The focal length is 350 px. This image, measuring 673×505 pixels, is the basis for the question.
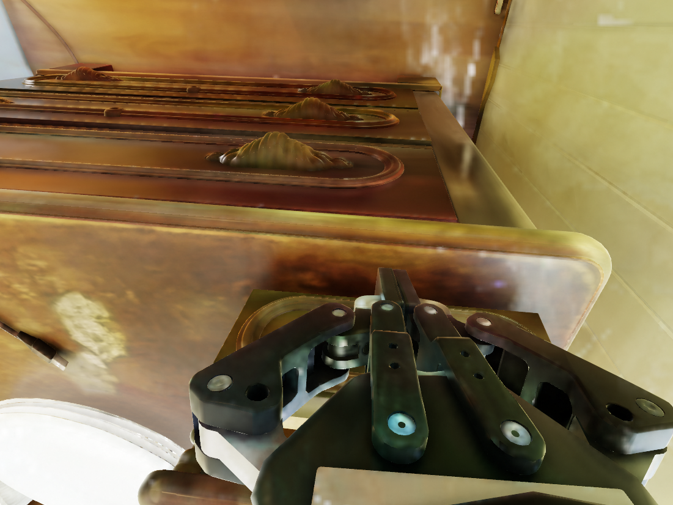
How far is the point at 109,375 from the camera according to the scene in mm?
331

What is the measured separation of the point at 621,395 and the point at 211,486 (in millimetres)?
185

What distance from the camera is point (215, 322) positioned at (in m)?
0.271

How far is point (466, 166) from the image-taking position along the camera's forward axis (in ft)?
1.129

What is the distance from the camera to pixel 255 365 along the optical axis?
93mm

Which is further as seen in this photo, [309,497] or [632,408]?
[632,408]

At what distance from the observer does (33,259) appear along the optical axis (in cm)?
25.9

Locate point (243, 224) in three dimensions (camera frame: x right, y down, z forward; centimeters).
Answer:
(-5.8, -1.8, 22.1)

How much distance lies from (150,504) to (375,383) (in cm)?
17.0

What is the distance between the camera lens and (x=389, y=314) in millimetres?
122

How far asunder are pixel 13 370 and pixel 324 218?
1.186ft

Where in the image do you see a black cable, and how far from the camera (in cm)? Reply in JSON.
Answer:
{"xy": [42, 347], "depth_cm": 30.7}

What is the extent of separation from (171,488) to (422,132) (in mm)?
424

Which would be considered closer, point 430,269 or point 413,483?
point 413,483

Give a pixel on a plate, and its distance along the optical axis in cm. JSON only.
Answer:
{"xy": [89, 470], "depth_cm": 40.0}

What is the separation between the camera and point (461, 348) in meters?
0.100

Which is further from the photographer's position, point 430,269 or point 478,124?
point 478,124

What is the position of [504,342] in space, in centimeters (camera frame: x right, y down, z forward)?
(5.6, 3.0, 11.4)

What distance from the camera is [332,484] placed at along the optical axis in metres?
0.063
